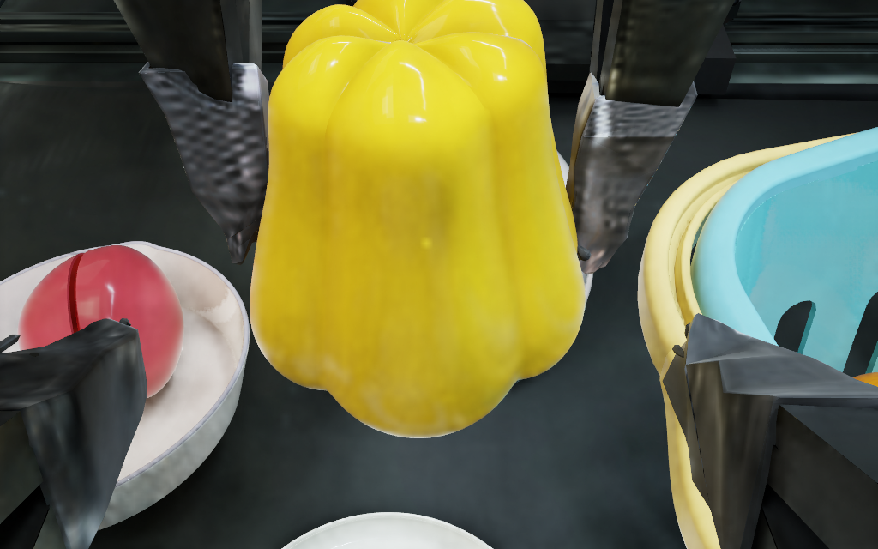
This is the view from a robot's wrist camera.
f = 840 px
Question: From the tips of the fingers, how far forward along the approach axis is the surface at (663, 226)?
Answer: 73 millimeters forward.

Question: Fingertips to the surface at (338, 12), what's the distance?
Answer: roughly 43 millimeters

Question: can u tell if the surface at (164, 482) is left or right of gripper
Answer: Left.

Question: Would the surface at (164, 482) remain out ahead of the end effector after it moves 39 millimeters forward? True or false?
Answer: true

